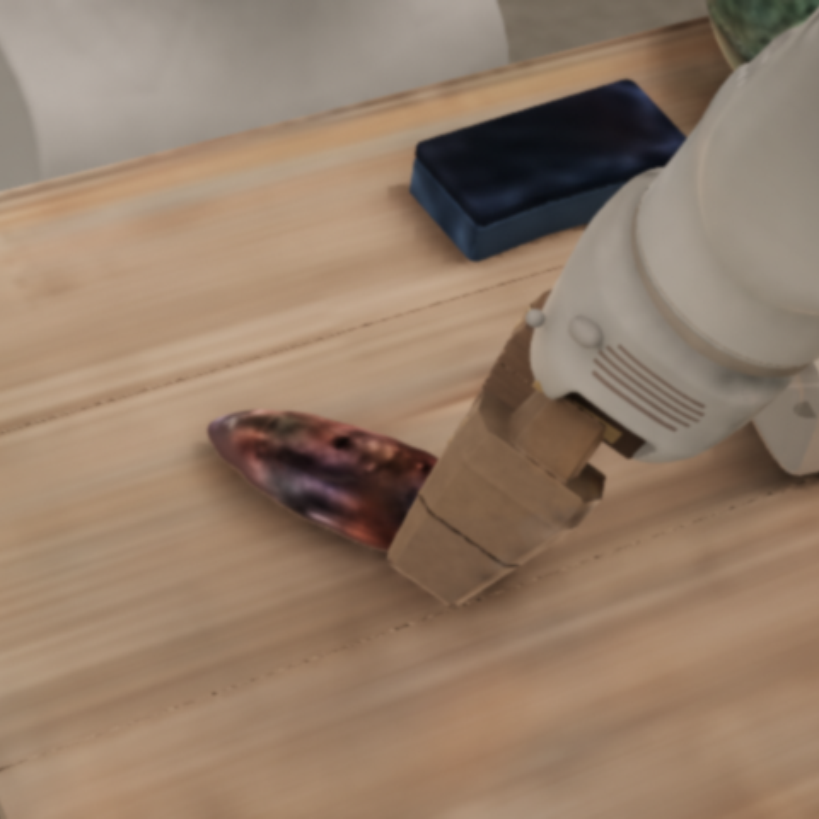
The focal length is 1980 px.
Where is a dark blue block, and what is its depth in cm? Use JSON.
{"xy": [528, 161], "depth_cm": 91.6}
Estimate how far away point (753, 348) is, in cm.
60.8
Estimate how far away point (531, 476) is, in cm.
67.2
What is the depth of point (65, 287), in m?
0.881
